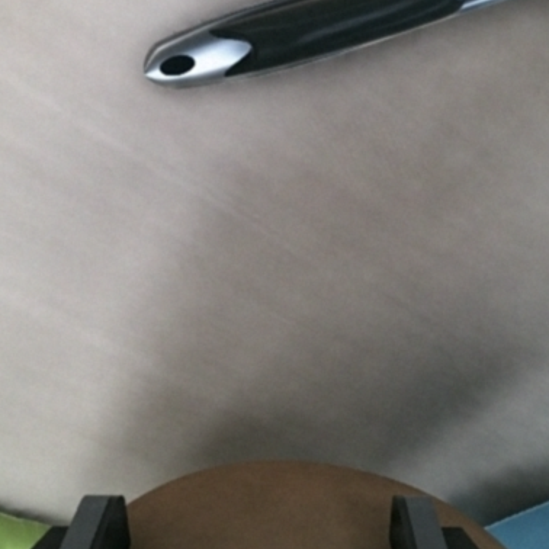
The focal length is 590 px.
### From the hand camera, give the metal ladle located at column 385, row 6's vertical offset from the gripper centerline. (Unit: centimetres) Use a full sentence.
In gripper coordinates, the vertical delta from the gripper's pointing axis to the metal ladle located at column 385, row 6 is 9.6 cm up.

### hmm, the metal ladle located at column 385, row 6... left of my hand or right? Use a full sentence.
With respect to the fingers, the metal ladle located at column 385, row 6 is located on the right.

### Give me the range from the camera to the metal ladle located at column 385, row 6. (Unit: centimetres) Use a full sentence.
The distance from the camera to the metal ladle located at column 385, row 6 is 15.6 cm.

